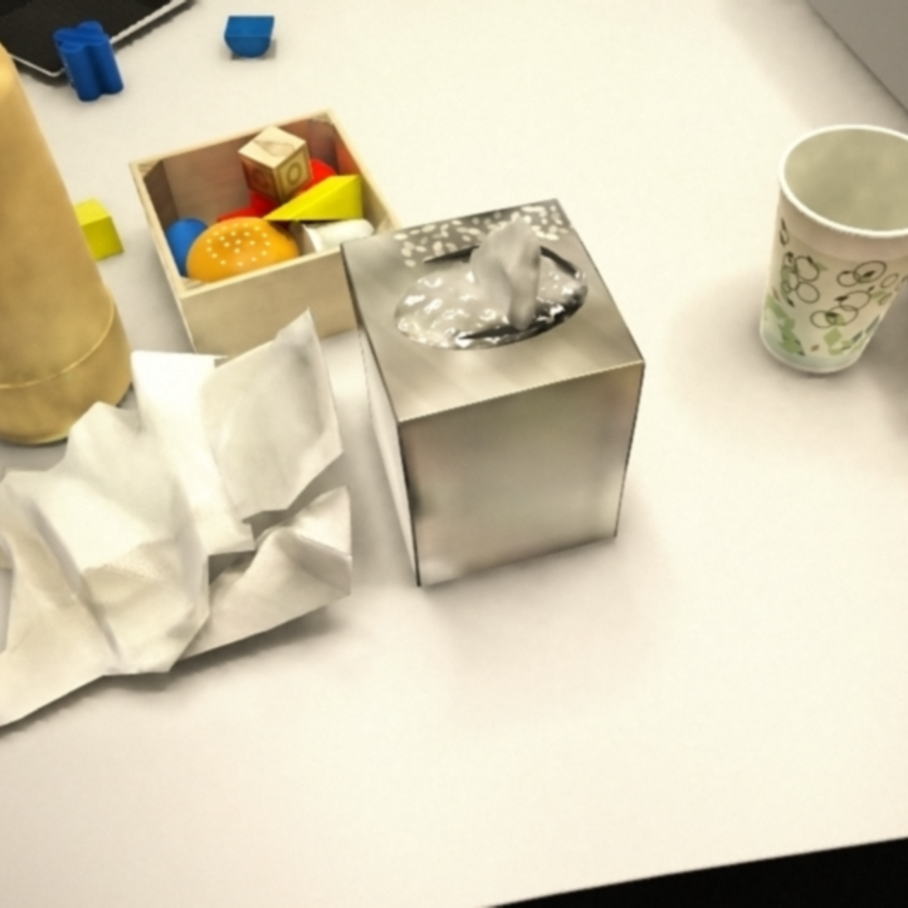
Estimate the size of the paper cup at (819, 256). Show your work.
True size ≈ 13.1 cm
Opposite edges: (764, 344), (898, 132)
Size in pixels = √((898 − 764)² + (344 − 132)²) = 251 px
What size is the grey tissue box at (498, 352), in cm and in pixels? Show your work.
True size ≈ 16.9 cm
Opposite edges: (466, 215), (547, 554)
Size in pixels = √((547 − 466)² + (554 − 215)²) = 349 px
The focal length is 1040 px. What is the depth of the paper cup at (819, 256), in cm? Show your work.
Depth = focal length × true size ÷ size in pixels = 1040 × 13.1 ÷ 251 = 54.3 cm
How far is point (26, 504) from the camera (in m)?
0.513
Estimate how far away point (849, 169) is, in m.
0.566
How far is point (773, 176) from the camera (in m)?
0.708
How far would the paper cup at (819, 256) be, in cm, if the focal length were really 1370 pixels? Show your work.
Depth = focal length × true size ÷ size in pixels = 1370 × 13.1 ÷ 251 = 71.5 cm
